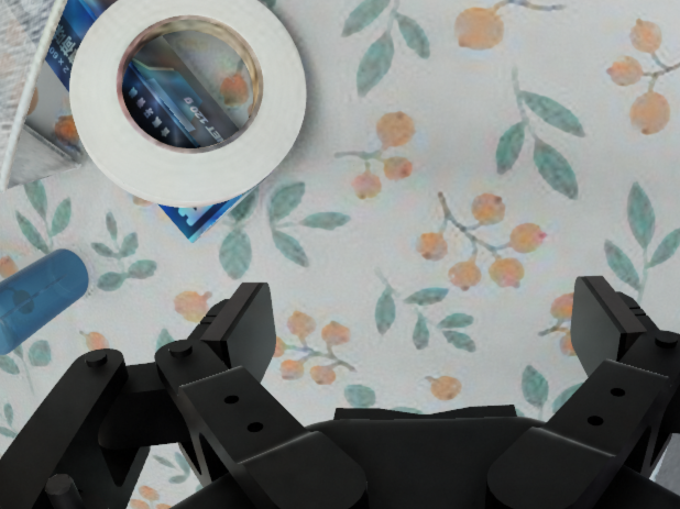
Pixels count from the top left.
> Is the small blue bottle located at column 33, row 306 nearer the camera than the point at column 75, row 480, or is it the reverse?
point at column 75, row 480
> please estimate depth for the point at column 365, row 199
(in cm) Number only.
34.0
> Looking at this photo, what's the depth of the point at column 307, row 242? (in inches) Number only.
14.0
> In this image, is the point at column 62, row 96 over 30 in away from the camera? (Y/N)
N.
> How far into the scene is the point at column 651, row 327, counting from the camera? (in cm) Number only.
11.3
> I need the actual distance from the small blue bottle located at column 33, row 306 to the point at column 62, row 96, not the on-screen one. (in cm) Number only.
14.5
